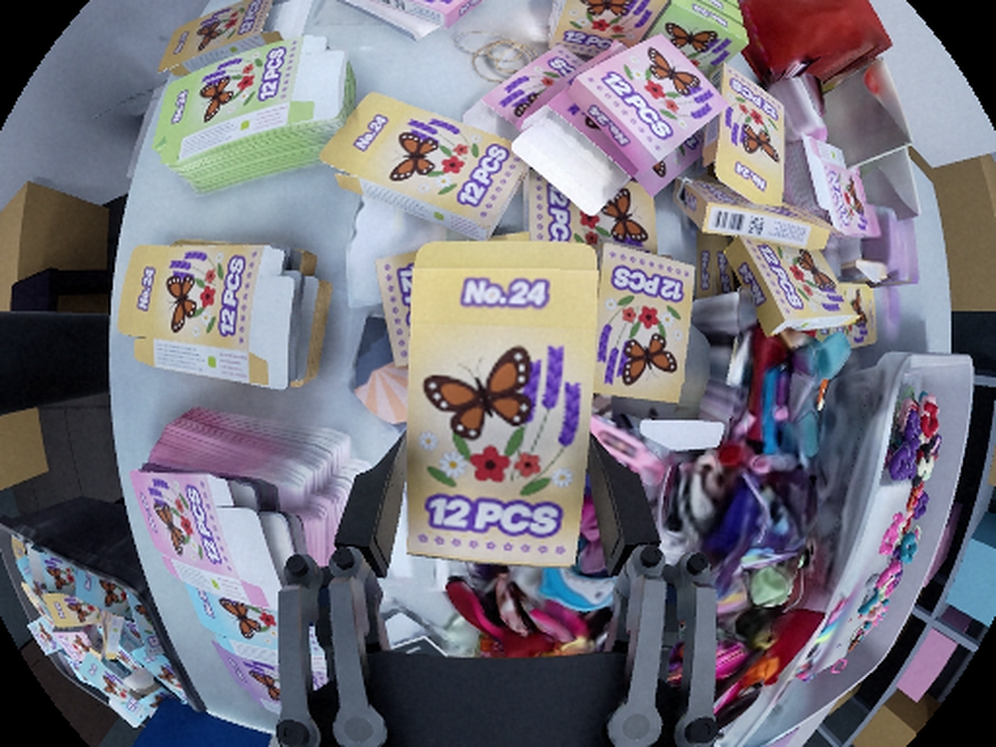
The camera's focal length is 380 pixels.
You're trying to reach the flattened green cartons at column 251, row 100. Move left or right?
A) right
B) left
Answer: B) left
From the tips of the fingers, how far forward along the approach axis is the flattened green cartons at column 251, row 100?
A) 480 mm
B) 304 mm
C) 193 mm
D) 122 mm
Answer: D) 122 mm
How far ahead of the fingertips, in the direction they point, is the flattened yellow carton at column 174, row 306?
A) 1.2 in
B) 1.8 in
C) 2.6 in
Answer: C) 2.6 in
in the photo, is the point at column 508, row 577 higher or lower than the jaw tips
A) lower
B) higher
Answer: A) lower
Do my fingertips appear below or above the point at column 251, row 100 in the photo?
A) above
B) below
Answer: B) below
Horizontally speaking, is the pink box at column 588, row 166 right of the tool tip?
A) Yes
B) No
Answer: A) Yes
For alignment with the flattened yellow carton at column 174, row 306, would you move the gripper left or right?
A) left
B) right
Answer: A) left
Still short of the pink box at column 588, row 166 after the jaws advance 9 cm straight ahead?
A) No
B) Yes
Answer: B) Yes
